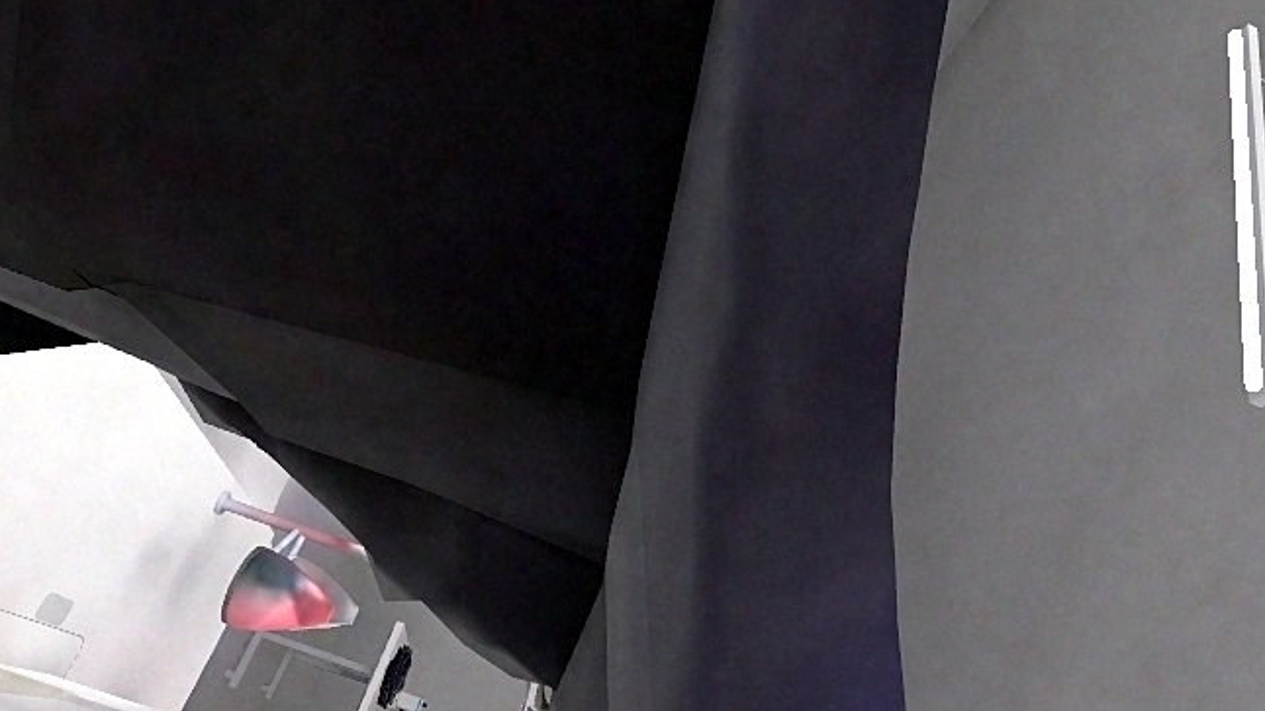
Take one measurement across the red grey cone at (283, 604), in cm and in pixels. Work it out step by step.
Actual size ≈ 9.9 cm
Edges: (237, 579), (318, 624)
Apparent size = √((318 − 237)² + (624 − 579)²) = 93 px
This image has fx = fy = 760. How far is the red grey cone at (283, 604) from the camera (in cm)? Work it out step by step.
Depth = focal length × actual size / apparent size = 760 × 9.9 / 93 = 80.9 cm
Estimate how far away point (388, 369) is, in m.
0.17
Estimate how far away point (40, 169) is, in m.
0.14
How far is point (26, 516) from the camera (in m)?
0.61
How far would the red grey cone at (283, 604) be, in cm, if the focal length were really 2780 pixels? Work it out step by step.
Depth = focal length × actual size / apparent size = 2780 × 9.9 / 93 = 295.9 cm
